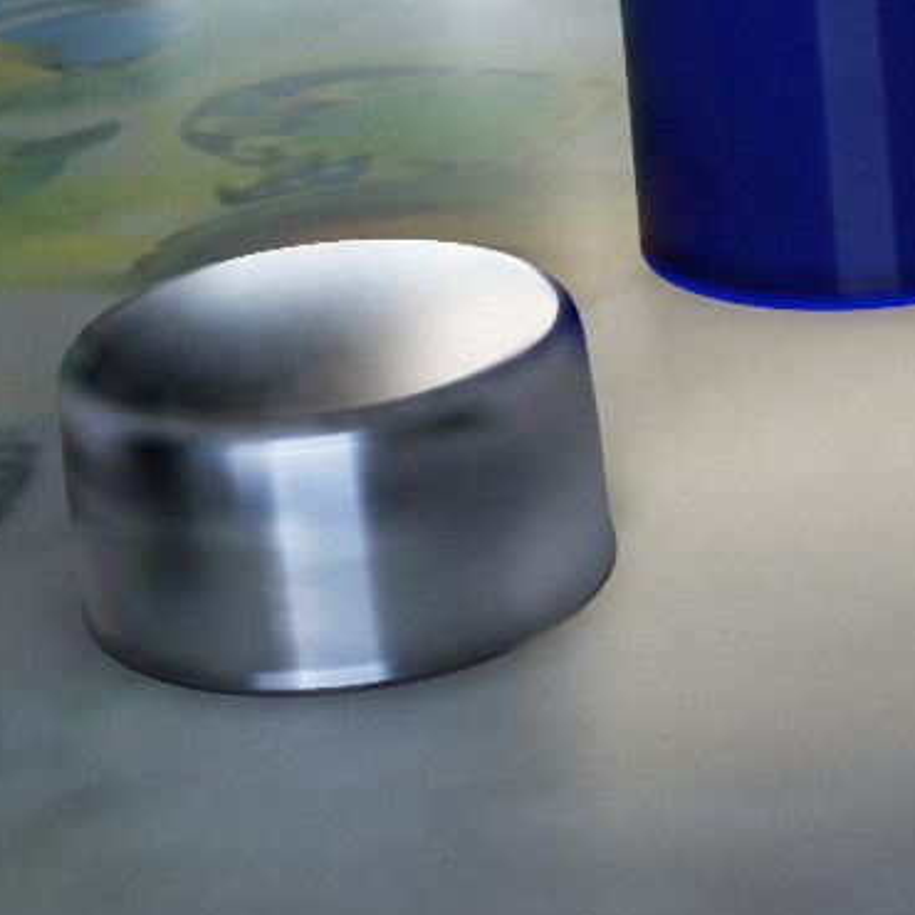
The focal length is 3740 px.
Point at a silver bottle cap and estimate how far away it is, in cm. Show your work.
Location: (295, 503)
Edge pixels: (69, 507), (600, 429)
Span in the image = √((600 - 69)² + (507 - 429)²) = 537 px
Real span ≈ 6.7 cm
Distance = focal length · real span / span in the image = 3740 · 6.7 / 537 = 46.7 cm
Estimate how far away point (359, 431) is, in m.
0.446
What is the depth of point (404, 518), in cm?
45.0
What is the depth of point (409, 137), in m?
0.653
